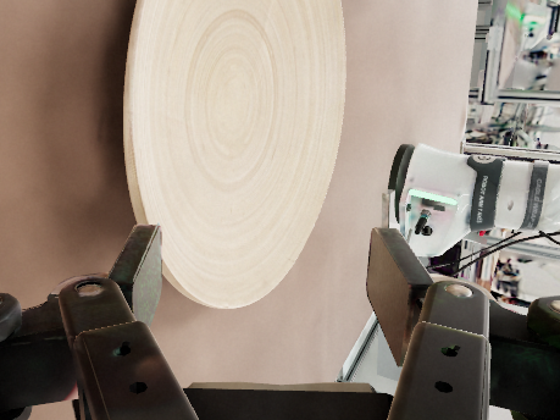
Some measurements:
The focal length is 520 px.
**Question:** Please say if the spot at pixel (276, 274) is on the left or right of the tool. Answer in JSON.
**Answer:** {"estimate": "right"}

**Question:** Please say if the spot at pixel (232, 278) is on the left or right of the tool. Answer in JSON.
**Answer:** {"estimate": "left"}

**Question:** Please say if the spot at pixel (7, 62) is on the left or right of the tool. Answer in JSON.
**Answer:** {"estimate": "left"}

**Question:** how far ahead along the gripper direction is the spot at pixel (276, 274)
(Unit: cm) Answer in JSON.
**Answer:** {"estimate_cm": 25.7}

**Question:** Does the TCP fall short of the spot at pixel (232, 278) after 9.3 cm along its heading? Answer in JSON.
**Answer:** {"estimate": true}

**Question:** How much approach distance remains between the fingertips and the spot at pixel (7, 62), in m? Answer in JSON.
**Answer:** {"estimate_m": 0.115}

